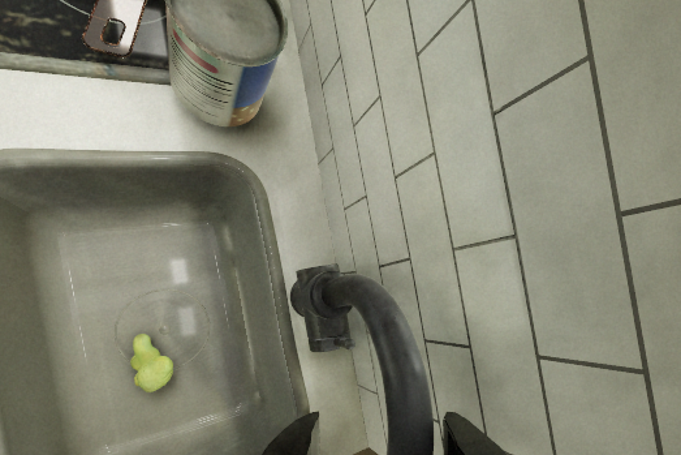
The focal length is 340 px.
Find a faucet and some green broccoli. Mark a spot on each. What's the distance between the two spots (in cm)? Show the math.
Faucet: pixel (409, 364), depth ≈ 14.4 cm
Green broccoli: pixel (152, 380), depth ≈ 25.6 cm
Difference in the image plane ≈ 18.7 cm
Depth difference = 25.6 - 14.4 = 11.2 cm
Total distance = √(difference in the image plane² + depth difference²) = √(18.7² + 11.2²) = 21.8 cm
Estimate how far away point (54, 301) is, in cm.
24.7
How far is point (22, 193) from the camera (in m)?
0.220
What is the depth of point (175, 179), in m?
0.253
